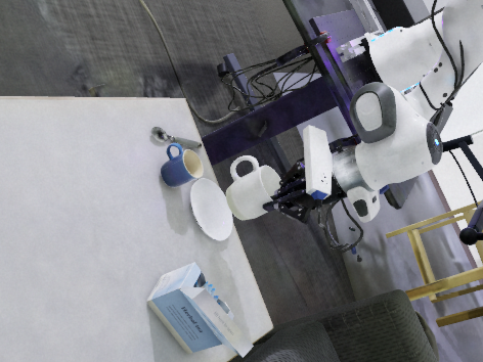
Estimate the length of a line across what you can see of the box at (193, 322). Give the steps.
Real size ≈ 10.2 cm
Opposite edges: (175, 337), (222, 301)
Apparent size = √((222 - 175)² + (337 - 301)²) = 59 px
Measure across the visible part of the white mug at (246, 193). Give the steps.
Real size ≈ 11.2 cm
Opposite edges: (235, 216), (260, 167)
Apparent size = √((260 - 235)² + (216 - 167)²) = 55 px
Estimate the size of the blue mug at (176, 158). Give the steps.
Real size ≈ 8.4 cm
Opposite edges: (170, 144), (187, 182)
Apparent size = √((187 - 170)² + (182 - 144)²) = 42 px
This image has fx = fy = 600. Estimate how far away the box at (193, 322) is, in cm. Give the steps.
Distance = focal length · real size / apparent size = 600 · 10.2 / 59 = 103.7 cm
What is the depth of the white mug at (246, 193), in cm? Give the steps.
Distance = focal length · real size / apparent size = 600 · 11.2 / 55 = 122.2 cm
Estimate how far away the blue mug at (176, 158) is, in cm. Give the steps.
Distance = focal length · real size / apparent size = 600 · 8.4 / 42 = 120.0 cm
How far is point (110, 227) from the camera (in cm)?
103.9
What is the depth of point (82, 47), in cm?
190.3
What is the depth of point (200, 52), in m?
2.520
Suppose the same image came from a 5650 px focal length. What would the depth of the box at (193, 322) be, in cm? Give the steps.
Distance = focal length · real size / apparent size = 5650 · 10.2 / 59 = 976.8 cm
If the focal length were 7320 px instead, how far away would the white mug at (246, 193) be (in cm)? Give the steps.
Distance = focal length · real size / apparent size = 7320 · 11.2 / 55 = 1490.6 cm
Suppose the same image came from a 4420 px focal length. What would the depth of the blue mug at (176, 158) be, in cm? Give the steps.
Distance = focal length · real size / apparent size = 4420 · 8.4 / 42 = 884.0 cm
